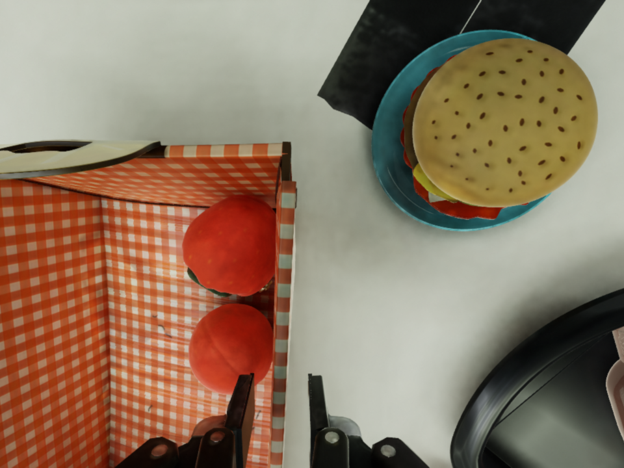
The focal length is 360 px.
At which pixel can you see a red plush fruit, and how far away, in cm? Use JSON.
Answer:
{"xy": [244, 260], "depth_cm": 16.6}

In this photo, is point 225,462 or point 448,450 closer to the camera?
point 225,462

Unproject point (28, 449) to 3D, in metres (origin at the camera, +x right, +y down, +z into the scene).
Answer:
(-0.173, 0.131, 0.212)

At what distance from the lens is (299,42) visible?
0.206 metres

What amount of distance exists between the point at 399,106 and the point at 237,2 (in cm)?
11.3

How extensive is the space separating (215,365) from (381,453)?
0.305ft

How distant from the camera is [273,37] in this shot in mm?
208

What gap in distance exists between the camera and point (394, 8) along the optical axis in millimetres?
194

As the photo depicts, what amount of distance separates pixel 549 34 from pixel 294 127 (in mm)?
137

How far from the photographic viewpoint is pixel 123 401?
263mm

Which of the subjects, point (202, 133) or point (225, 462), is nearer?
point (225, 462)

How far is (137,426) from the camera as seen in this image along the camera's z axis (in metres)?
0.261

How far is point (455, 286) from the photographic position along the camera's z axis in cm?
21.4

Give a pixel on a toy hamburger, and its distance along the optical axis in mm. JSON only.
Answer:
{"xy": [494, 119], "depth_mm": 133}

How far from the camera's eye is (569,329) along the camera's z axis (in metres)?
0.177

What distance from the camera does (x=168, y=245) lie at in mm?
233

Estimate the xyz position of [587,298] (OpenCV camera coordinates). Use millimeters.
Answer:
(150, 35, 202)

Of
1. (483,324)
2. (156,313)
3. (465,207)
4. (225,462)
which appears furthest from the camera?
(156,313)

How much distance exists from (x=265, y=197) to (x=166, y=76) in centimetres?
11.3
